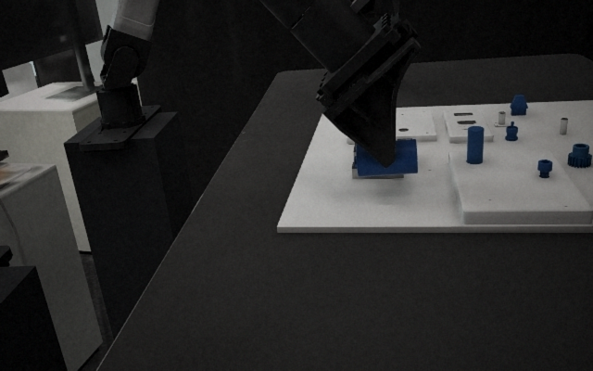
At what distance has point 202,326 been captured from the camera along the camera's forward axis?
408 mm

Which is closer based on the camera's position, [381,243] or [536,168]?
[381,243]

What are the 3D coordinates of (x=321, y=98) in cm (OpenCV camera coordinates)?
(2.2, -7.6, 50.3)

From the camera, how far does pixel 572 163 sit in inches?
23.45

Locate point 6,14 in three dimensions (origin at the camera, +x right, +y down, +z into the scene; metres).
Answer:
(-0.911, -0.536, 1.788)

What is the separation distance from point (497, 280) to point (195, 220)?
29.0 centimetres

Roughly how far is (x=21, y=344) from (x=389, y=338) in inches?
12.52

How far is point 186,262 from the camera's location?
49.2 centimetres

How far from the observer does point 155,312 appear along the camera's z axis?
0.428 meters

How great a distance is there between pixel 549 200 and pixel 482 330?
0.177 m

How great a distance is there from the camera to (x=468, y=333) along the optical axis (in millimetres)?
376

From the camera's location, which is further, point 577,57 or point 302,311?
point 577,57

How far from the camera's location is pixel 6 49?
1810mm

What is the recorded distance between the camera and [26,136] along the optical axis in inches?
76.54

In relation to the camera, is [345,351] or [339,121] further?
[339,121]

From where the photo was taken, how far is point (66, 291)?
1.425 metres

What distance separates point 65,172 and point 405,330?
180.5 centimetres
